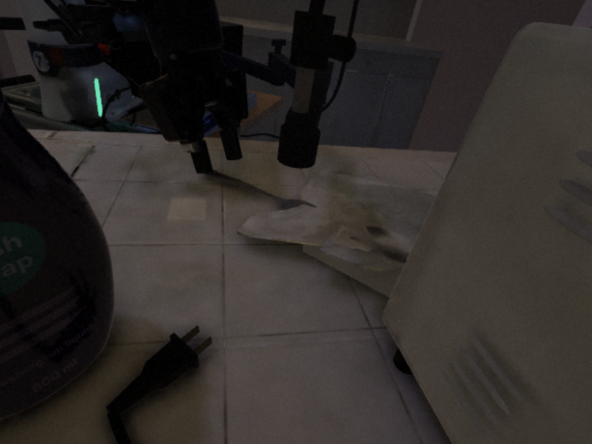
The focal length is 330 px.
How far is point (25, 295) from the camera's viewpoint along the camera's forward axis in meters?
0.145

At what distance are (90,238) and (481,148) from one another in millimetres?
195

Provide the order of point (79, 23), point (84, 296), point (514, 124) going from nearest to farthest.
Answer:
point (514, 124) < point (84, 296) < point (79, 23)

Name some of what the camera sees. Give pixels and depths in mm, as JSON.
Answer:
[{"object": "towel", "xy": [374, 241], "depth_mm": 322}, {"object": "metal spoon", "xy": [217, 176], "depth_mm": 408}, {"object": "black power plug", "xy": [164, 368], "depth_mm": 186}]

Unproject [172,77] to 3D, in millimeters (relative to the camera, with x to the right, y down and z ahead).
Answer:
(-123, -143, 324)

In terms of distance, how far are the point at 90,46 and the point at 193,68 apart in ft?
1.568

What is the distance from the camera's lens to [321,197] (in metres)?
0.389

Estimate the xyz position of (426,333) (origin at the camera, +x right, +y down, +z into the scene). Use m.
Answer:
(0.074, 0.064, 0.187)

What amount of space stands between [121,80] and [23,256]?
765 millimetres

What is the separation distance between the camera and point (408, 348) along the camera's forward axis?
20.3cm

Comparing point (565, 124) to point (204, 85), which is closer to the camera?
point (565, 124)

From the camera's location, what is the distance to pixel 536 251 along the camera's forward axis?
12.6 cm

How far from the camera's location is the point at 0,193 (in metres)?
0.118

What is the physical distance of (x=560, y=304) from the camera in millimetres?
118

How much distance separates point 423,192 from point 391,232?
139 millimetres

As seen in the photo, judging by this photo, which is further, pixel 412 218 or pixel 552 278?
pixel 412 218

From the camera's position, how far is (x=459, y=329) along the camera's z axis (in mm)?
163

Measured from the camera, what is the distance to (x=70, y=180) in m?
0.150
